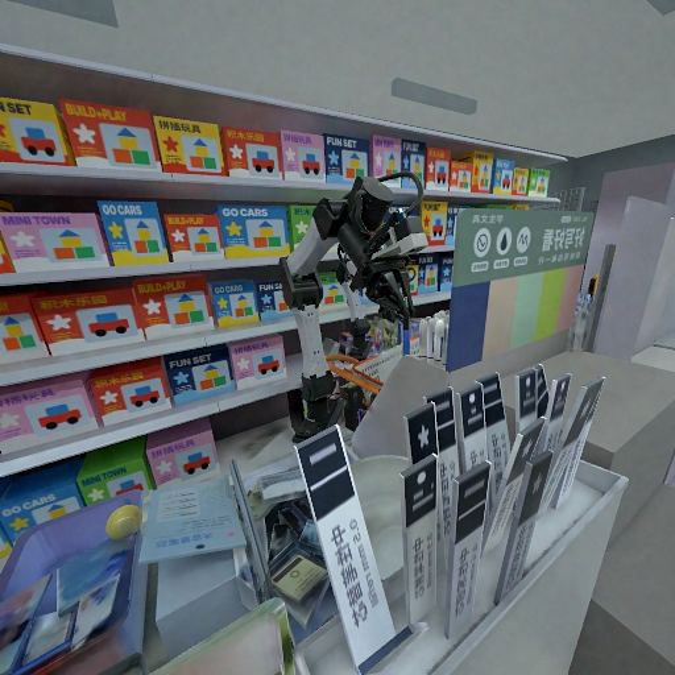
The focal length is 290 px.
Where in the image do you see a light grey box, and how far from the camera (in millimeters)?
(547, 637), 219 millimeters

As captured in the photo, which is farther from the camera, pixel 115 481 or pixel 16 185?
pixel 115 481

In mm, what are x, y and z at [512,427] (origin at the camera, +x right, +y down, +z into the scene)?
(203, 105, 331)

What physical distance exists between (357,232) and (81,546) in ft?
2.203

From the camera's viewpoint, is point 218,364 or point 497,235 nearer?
point 497,235

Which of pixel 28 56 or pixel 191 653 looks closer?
pixel 191 653

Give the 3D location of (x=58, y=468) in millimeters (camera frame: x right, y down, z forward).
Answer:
(-1317, 620, 1348)

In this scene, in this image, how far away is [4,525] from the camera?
116.3cm

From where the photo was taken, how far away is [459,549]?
0.141 meters

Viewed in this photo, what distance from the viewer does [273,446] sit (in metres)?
1.770

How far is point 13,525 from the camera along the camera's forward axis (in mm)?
1178

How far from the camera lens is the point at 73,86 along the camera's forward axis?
1.002 metres

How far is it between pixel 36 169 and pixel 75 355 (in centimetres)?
65.7

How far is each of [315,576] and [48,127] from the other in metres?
1.498

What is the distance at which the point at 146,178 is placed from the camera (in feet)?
3.397

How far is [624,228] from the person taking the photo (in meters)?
0.411

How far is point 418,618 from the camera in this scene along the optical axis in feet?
0.553

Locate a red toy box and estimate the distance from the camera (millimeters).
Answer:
[173, 306], 1303 millimeters

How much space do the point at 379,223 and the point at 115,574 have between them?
60.4 centimetres
